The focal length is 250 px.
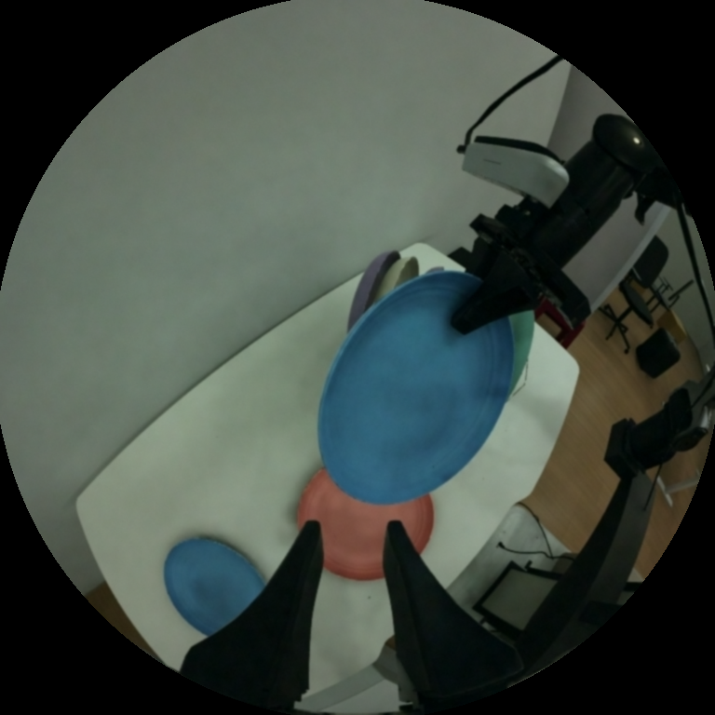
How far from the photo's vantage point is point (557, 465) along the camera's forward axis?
3.388 ft

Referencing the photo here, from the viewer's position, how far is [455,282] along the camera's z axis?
0.171 m

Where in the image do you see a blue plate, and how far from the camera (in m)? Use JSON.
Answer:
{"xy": [396, 367], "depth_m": 0.183}

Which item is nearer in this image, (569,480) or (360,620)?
(360,620)

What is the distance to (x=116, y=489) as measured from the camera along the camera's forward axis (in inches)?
11.31

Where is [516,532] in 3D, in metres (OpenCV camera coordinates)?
(0.491, 0.543, 0.530)

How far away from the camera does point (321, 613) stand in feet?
0.778

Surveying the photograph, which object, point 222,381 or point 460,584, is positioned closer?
point 222,381

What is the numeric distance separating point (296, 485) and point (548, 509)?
1.421 metres

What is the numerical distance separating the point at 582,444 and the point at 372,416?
1.780 metres

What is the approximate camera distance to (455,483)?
35.7 cm

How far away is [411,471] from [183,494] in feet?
1.271

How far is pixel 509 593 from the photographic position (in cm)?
37.2

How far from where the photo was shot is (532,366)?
481 mm

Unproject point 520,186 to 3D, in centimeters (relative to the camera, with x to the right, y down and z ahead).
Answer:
(7.8, -8.1, 8.1)

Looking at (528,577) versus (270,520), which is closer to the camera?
(270,520)

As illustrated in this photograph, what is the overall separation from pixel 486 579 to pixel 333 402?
0.795 meters

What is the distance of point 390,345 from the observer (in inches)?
6.92
